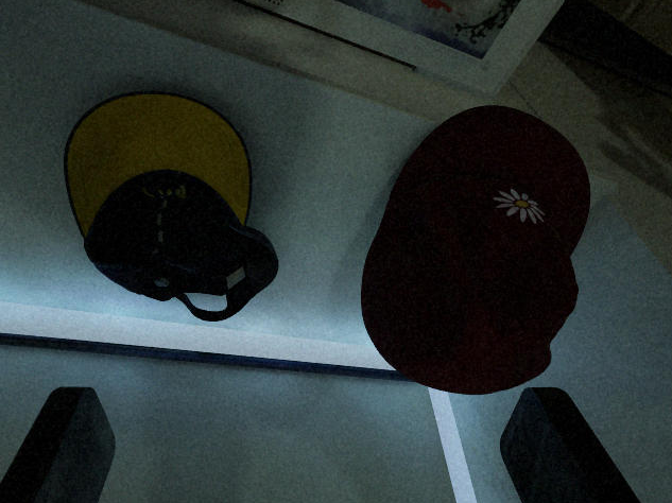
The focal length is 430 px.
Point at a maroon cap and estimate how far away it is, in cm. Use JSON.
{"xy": [416, 264], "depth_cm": 36.9}
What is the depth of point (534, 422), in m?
0.082
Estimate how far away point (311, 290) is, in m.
0.596
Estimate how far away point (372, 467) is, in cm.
59.7
